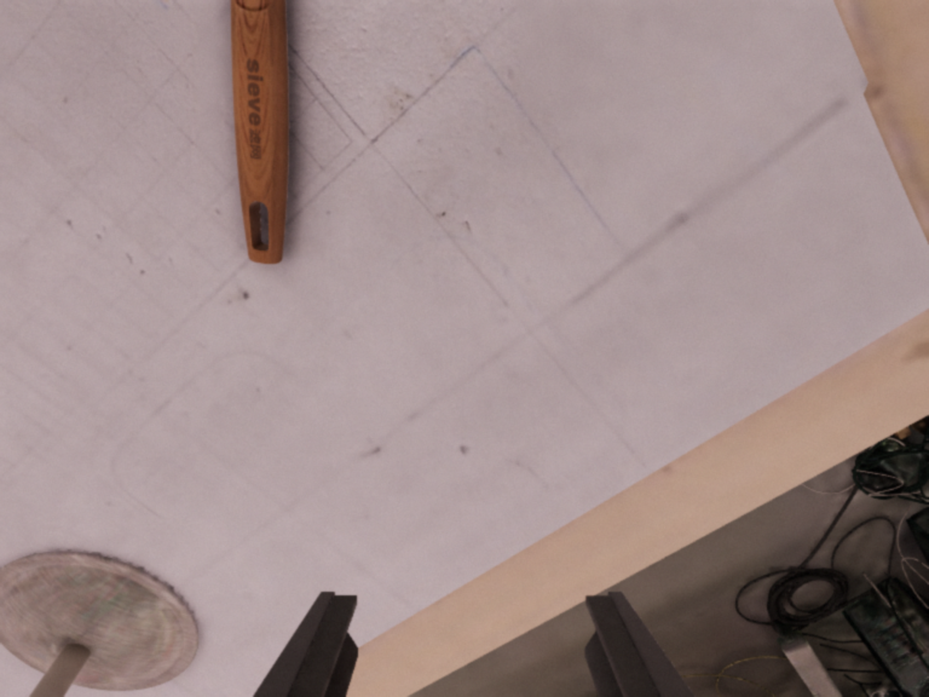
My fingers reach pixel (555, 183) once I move 4.2 cm right, 16.5 cm up and 8.2 cm forward.
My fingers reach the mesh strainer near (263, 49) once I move 8.4 cm left, 20.9 cm up and 4.4 cm forward.
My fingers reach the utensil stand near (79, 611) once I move 26.2 cm left, 10.0 cm down and 15.9 cm forward.
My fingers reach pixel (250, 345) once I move 12.0 cm left, 8.4 cm up and 11.0 cm forward.
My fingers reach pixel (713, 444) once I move 16.2 cm right, 1.4 cm up and 16.2 cm forward.
